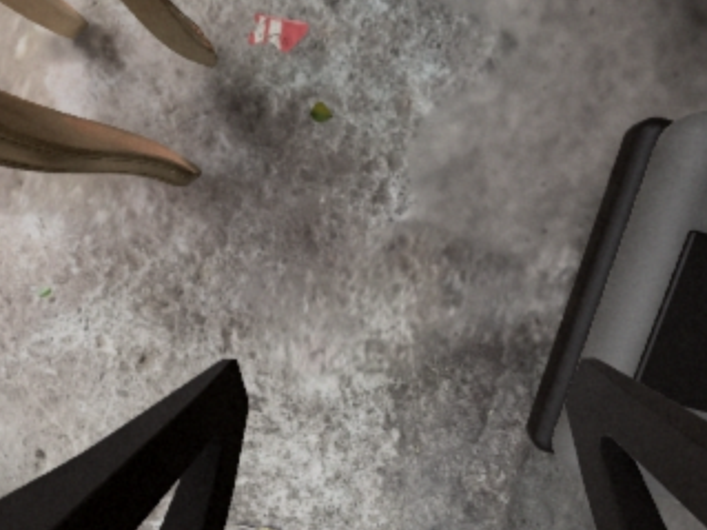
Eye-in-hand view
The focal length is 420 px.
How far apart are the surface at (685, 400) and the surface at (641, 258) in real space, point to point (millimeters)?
That's roughly 178 mm.
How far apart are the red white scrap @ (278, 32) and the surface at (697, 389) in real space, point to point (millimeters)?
That's roughly 734 mm.
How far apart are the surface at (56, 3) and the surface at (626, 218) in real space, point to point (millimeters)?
That's roughly 794 mm.
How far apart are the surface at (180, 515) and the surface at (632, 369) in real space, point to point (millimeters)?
That's roughly 542 mm.
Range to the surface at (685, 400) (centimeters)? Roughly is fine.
It's roughly 44 cm from the lens.
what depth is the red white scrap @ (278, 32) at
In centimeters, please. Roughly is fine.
Roughly 67 cm from the viewpoint.
